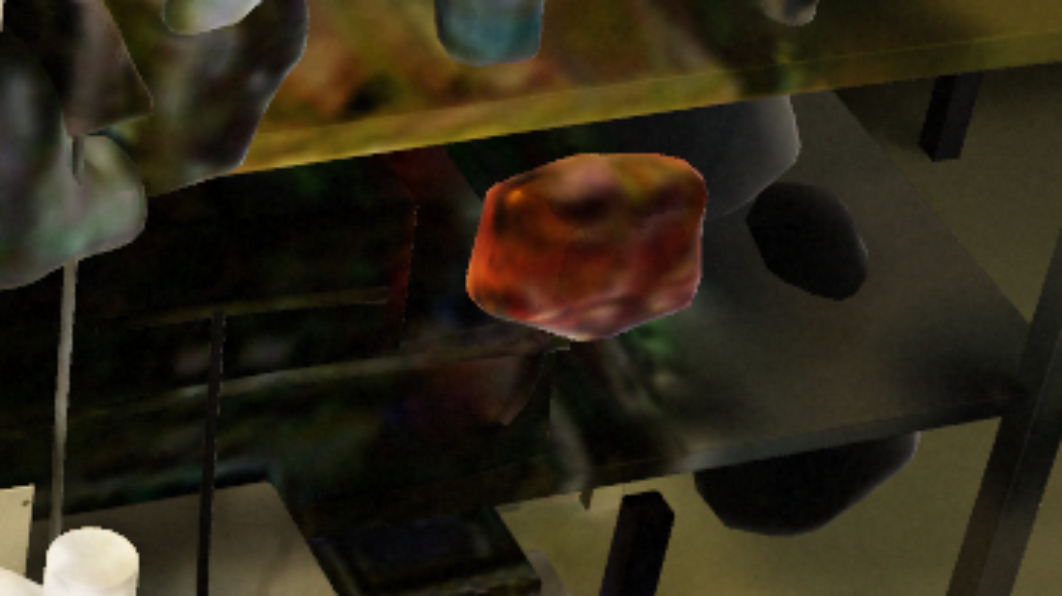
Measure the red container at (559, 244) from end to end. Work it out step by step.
True span ≈ 14.3 cm
Edge pixels: (477, 233), (699, 255)
Span in the image = √((699 − 477)² + (255 − 233)²) = 223 px
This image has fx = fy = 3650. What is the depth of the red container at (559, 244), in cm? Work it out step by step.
Depth = focal length × true span / span in the image = 3650 × 14.3 / 223 = 234.1 cm
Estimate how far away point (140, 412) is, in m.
2.393
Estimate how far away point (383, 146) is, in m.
2.300
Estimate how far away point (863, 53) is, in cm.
242.6
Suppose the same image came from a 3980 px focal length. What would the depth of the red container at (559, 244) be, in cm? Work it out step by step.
Depth = focal length × true span / span in the image = 3980 × 14.3 / 223 = 255.2 cm
